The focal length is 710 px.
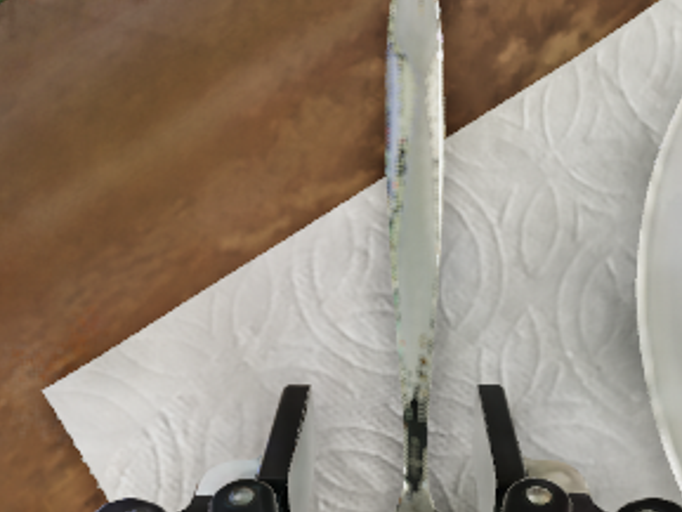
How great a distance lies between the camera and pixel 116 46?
0.222m

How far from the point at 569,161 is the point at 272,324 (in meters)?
0.094

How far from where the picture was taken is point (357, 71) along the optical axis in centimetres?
21.3

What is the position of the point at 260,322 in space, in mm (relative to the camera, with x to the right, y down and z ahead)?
(-21, 18, 194)

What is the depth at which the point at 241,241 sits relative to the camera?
20.4 centimetres

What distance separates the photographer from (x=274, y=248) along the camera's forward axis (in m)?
0.199

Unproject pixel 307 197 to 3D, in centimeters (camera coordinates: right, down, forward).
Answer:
(-0.9, -1.6, 20.5)

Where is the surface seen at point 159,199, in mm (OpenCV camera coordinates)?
(-51, -15, 209)

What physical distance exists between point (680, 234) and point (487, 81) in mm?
72

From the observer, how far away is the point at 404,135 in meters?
0.198

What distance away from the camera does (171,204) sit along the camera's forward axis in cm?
20.8

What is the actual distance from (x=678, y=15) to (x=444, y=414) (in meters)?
0.130

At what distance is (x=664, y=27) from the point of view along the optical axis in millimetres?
201

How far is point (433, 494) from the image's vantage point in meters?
0.180

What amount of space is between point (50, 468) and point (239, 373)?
0.185 feet

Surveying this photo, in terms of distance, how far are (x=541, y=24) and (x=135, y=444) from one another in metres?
0.164

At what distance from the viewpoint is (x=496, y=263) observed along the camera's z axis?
7.60 inches

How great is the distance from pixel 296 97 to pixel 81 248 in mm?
74
